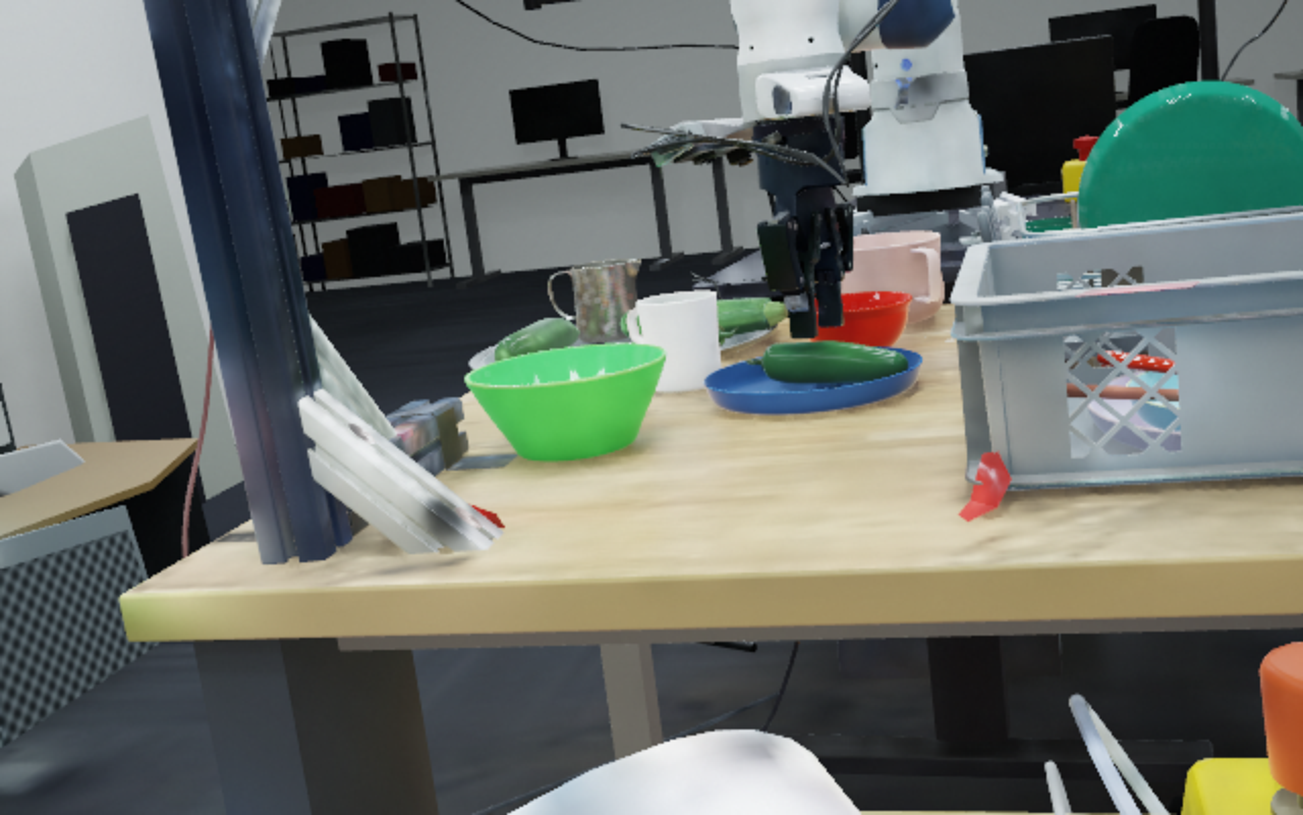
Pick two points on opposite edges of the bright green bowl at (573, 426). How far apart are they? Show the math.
Actual size: about 12.6 cm
Opposite edges: (486, 414), (653, 393)
Size in pixels = sqrt((653 - 486)^2 + (414 - 393)^2) = 168 px
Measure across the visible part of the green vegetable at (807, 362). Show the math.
Actual size: about 13.8 cm
Opposite edges: (747, 362), (907, 362)
Size in pixels = 907 - 747 = 160 px
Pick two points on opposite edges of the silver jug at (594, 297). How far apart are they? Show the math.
Actual size: about 8.7 cm
Opposite edges: (594, 263), (594, 341)
Size in pixels = 341 - 263 = 78 px
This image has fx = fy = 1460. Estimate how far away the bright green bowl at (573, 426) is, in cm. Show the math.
Depth = focal length * actual size / size in pixels = 1460 * 12.6 / 168 = 109.5 cm
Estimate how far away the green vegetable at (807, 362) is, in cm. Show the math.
Depth = focal length * actual size / size in pixels = 1460 * 13.8 / 160 = 125.9 cm
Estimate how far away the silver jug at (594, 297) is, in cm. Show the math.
Depth = focal length * actual size / size in pixels = 1460 * 8.7 / 78 = 162.8 cm
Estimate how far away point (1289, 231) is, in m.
1.051
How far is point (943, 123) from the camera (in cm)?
177.6
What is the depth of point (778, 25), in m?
1.159
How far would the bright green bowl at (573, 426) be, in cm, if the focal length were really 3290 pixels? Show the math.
Depth = focal length * actual size / size in pixels = 3290 * 12.6 / 168 = 246.8 cm
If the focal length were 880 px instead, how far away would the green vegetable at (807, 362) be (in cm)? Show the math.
Depth = focal length * actual size / size in pixels = 880 * 13.8 / 160 = 75.9 cm
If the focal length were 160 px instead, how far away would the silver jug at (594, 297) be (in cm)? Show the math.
Depth = focal length * actual size / size in pixels = 160 * 8.7 / 78 = 17.8 cm
